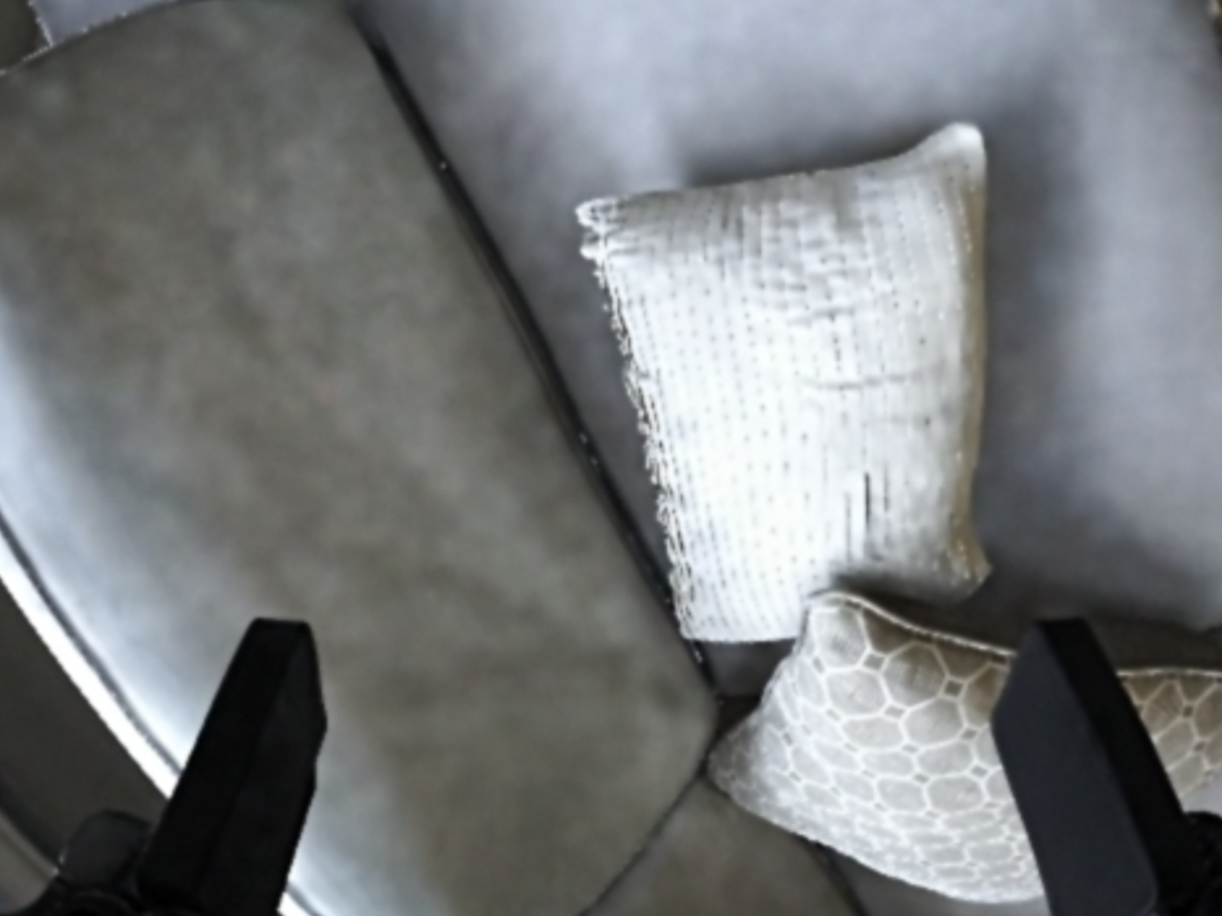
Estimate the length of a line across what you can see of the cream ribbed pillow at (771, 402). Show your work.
Real span ≈ 24.4 cm
Edges: (641, 430), (986, 357)
Span in the image = sqrt((986 - 641)^2 + (430 - 357)^2) = 353 px
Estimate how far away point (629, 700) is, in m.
0.714
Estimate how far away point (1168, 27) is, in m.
0.417
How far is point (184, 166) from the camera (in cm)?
48.0
